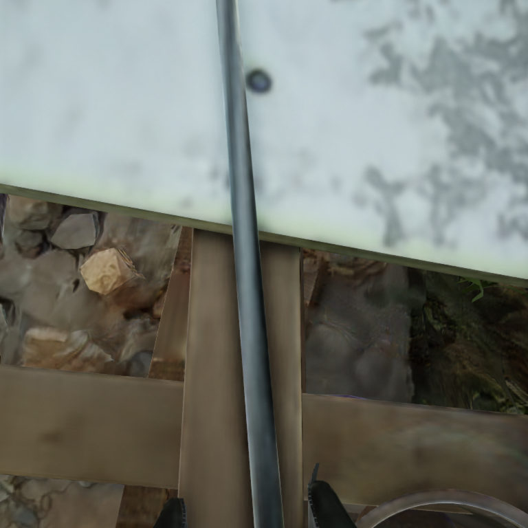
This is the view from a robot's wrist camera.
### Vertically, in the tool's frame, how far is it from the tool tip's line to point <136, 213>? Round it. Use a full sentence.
In the wrist camera image, the vertical offset of point <136, 213> from the gripper's pointing line is 5 cm up.

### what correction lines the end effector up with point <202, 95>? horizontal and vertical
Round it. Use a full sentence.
The end effector points straight at point <202, 95> after shifting 1 cm left and 8 cm up.

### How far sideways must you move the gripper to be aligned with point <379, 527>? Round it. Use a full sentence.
The lateral shift required before the jaws line up with point <379, 527> is 6 cm right.

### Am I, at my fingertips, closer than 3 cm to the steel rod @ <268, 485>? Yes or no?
Yes.

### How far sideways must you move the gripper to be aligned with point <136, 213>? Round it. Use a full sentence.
Lining my fingers up with point <136, 213> takes a sideways move of 3 cm left.

